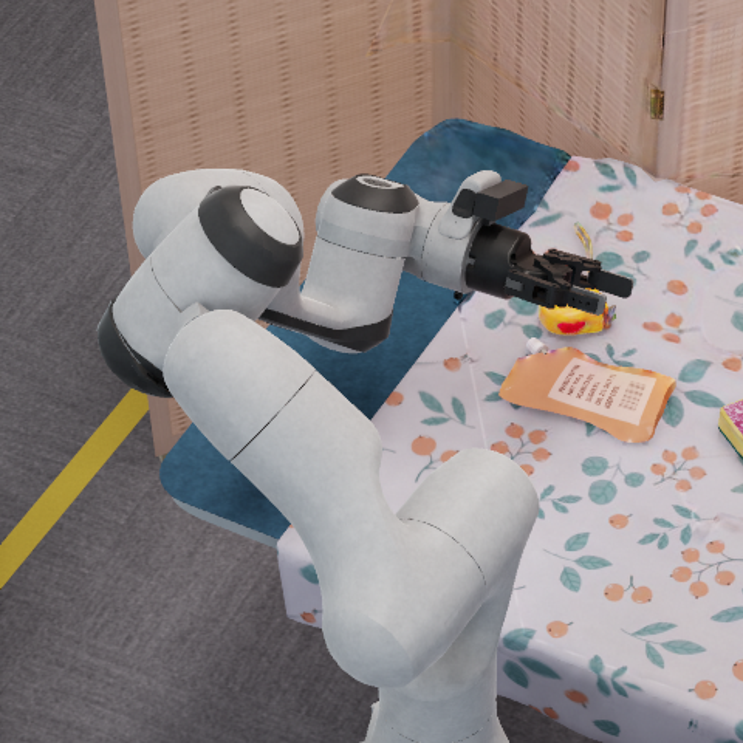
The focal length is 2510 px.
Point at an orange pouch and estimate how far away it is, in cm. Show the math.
Pixel: (632, 410)
Edge pixels: (514, 364), (662, 414)
Span in pixels = sqrt((662 - 514)**2 + (414 - 364)**2) = 156 px
Real span ~ 18.5 cm
Depth = focal length * real span / span in pixels = 2510 * 18.5 / 156 = 297.7 cm
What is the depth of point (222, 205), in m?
2.209
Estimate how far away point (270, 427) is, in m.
2.153
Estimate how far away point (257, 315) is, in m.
2.254
